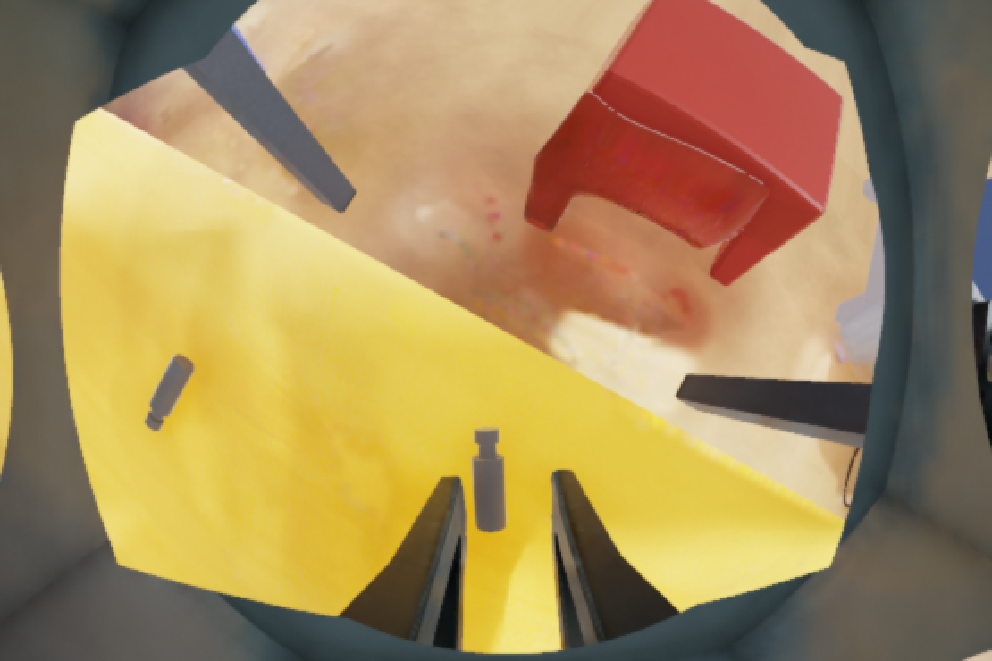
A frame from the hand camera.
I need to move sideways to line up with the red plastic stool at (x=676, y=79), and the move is 18.7 cm right.
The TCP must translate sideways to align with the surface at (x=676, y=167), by 19.7 cm right.
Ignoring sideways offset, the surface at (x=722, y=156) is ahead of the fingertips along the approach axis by 36.6 cm.
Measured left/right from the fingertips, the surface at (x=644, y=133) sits 15.5 cm right.
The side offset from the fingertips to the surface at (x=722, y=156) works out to 24.1 cm right.
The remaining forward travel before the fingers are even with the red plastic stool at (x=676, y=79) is 39.0 cm.
